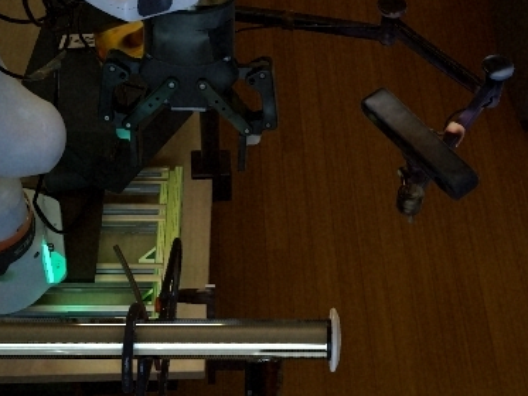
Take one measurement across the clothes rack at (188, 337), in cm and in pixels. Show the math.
Actual span ≈ 10.5 cm
Edges: (168, 359), (339, 350)
Span in pixels = sqrt((339 - 168)^2 + (359 - 350)^2) = 171 px
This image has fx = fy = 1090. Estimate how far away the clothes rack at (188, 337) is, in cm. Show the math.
Depth = focal length * actual span / span in pixels = 1090 * 10.5 / 171 = 66.9 cm
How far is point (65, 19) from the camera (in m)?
1.921
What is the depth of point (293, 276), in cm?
263.0
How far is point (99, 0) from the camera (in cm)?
81.6
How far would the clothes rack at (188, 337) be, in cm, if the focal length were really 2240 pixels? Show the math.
Depth = focal length * actual span / span in pixels = 2240 * 10.5 / 171 = 137.5 cm
